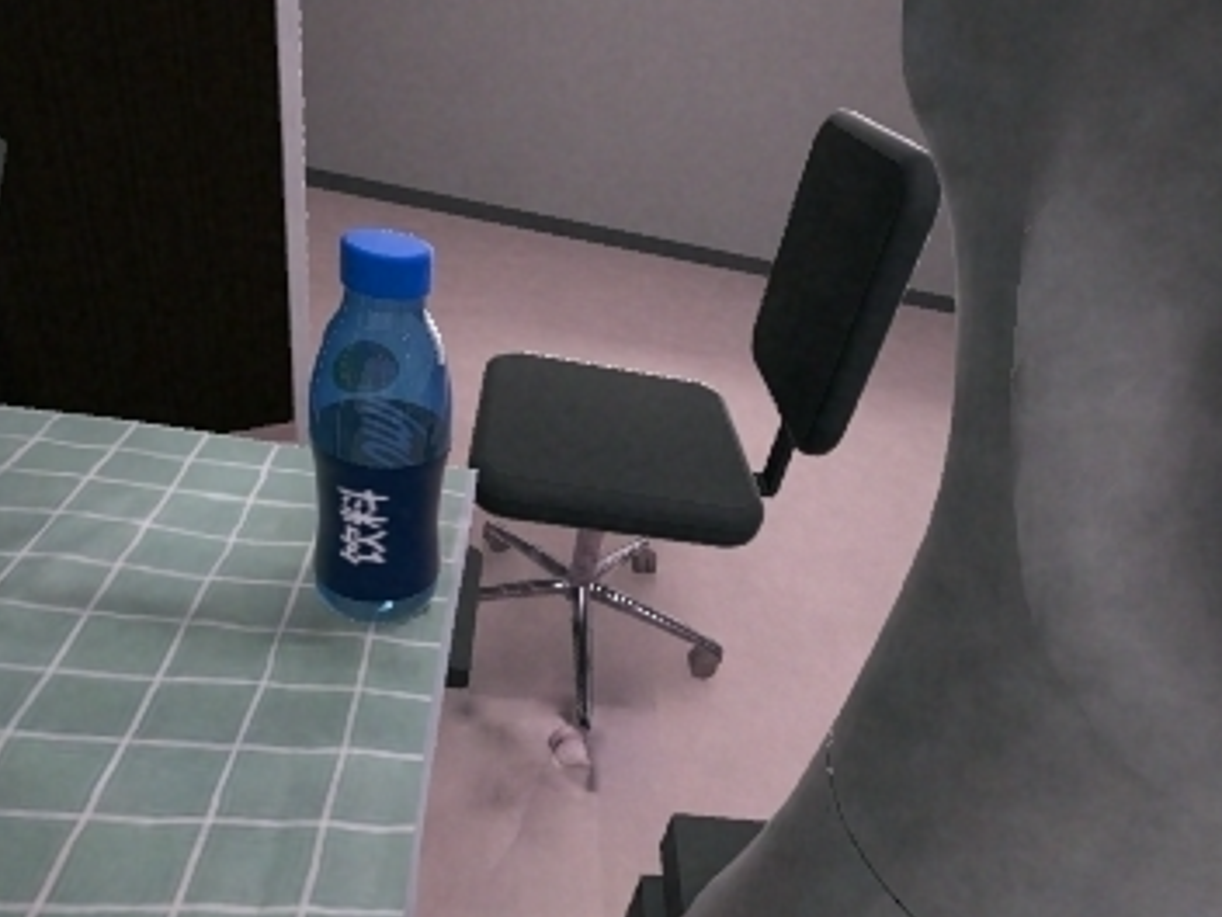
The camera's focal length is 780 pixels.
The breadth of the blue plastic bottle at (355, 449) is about 6.6 cm.
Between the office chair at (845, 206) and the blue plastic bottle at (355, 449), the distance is 93.1 cm.
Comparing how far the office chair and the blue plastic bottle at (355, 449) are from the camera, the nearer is the blue plastic bottle.
